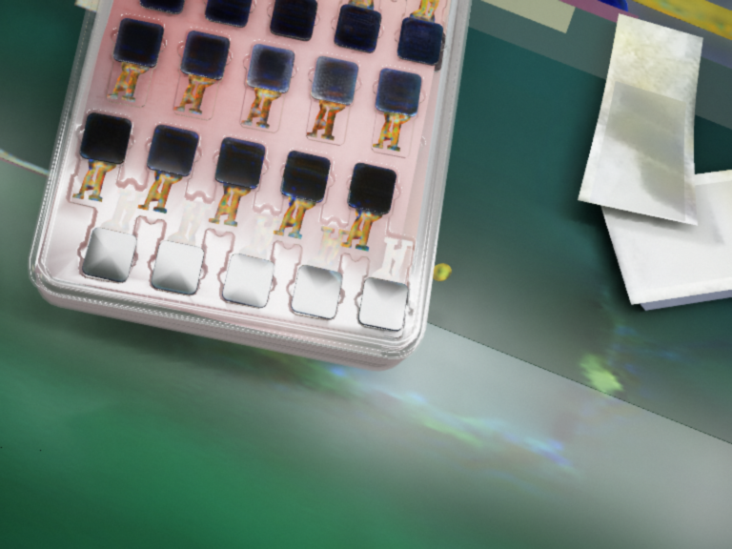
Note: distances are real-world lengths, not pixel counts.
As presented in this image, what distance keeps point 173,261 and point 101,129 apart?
11.9 centimetres

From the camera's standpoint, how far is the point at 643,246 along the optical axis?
1123 mm

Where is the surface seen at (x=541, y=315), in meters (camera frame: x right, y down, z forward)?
(0.145, 0.034, 1.112)

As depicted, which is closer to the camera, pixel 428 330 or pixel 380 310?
pixel 380 310

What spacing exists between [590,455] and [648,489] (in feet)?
0.177

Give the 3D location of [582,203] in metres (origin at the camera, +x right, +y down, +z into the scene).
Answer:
(0.185, -0.060, 1.147)

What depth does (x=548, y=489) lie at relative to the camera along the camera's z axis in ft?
3.508

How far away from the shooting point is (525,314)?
111.0 cm

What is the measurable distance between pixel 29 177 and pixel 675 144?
53.9cm

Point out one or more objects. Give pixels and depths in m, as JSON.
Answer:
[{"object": "black screen", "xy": [101, 140], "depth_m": 1.024}]

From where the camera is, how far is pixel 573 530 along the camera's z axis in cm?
106.3

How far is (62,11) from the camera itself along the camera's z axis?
1.127 metres

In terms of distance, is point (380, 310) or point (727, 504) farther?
point (727, 504)

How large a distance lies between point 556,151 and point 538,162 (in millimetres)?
20

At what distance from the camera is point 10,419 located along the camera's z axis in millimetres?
1023

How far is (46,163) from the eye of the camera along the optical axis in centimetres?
108.6

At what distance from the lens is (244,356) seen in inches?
41.89

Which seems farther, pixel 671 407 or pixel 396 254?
pixel 671 407
